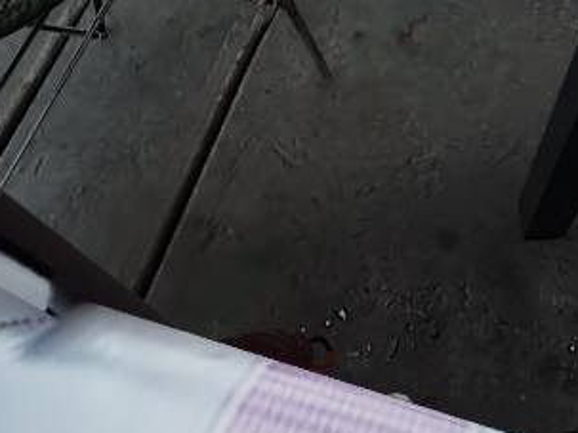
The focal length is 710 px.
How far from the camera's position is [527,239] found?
874 mm

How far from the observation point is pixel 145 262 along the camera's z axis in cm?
75.9

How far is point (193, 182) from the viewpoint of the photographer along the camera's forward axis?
80.7 cm

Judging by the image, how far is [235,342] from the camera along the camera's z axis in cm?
30.3

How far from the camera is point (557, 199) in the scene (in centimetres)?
77.9

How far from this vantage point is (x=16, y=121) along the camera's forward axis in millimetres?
883
